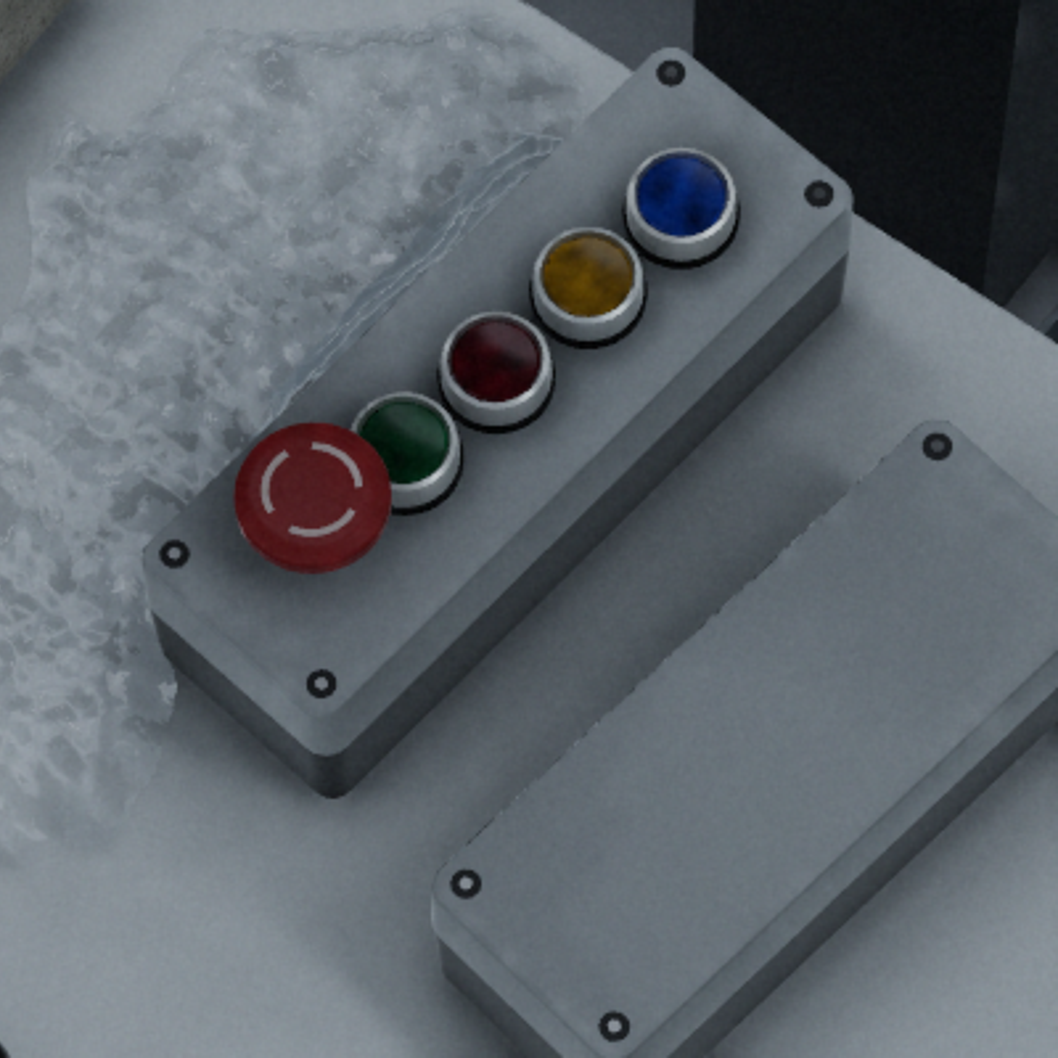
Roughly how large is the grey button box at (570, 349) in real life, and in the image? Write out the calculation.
Real span ≈ 21.6 cm
Edge pixels: (213, 700), (788, 135)
Span in pixels = √((788 - 213)² + (700 - 135)²) = 806 px
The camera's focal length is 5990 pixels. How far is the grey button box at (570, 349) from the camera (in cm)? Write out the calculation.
Depth = focal length · real span / span in pixels = 5990 · 21.6 / 806 = 160.5 cm
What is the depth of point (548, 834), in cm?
153.2
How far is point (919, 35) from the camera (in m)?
2.179
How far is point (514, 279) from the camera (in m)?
1.593
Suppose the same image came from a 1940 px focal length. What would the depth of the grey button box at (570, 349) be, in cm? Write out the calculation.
Depth = focal length · real span / span in pixels = 1940 · 21.6 / 806 = 52.0 cm
